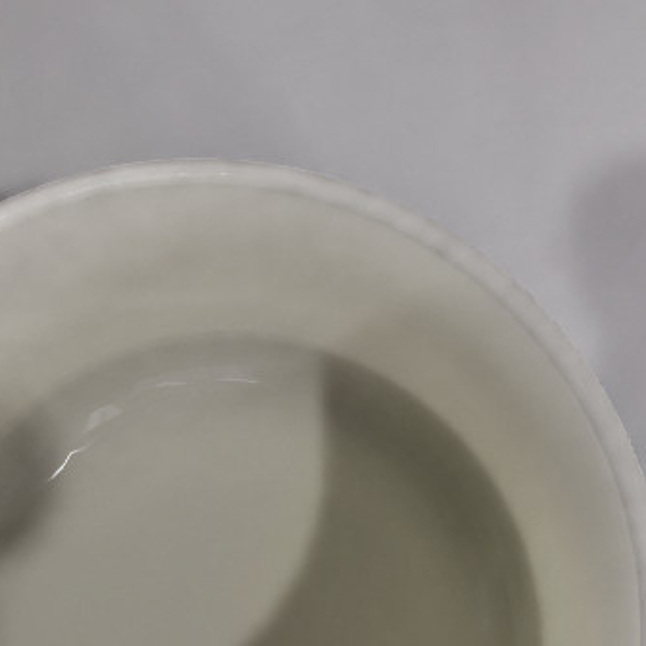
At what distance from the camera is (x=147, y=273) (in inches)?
6.49

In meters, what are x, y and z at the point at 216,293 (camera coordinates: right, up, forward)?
(-0.013, 0.004, 0.178)

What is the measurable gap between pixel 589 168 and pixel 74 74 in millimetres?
83

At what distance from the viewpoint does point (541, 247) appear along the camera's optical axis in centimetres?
22.5

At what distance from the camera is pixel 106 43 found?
0.760 feet

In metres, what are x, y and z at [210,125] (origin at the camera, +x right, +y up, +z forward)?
(-0.018, 0.031, 0.228)

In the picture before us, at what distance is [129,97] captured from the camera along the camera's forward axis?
0.752ft

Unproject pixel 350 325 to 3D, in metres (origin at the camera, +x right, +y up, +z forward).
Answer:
(0.004, 0.000, 0.182)

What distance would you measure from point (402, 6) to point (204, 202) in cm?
10.7

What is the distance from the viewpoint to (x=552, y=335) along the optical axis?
0.416ft

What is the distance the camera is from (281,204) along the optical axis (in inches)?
5.36

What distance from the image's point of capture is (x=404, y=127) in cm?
22.9

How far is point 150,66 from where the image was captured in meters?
0.23

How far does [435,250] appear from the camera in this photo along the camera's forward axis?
130 millimetres
